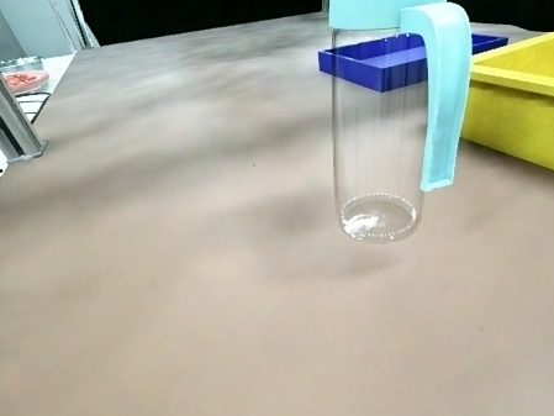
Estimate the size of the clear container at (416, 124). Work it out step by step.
True size: about 15.1 cm
Opposite edges: (401, 10), (401, 240)
Size in pixels = 240 - 10 = 230 px
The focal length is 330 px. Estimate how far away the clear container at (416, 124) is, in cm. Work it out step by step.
Depth = focal length * true size / size in pixels = 330 * 15.1 / 230 = 21.7 cm
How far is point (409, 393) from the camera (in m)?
0.17
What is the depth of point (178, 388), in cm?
18.8
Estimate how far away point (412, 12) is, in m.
0.16
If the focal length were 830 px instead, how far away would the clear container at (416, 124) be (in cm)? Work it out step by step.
Depth = focal length * true size / size in pixels = 830 * 15.1 / 230 = 54.5 cm
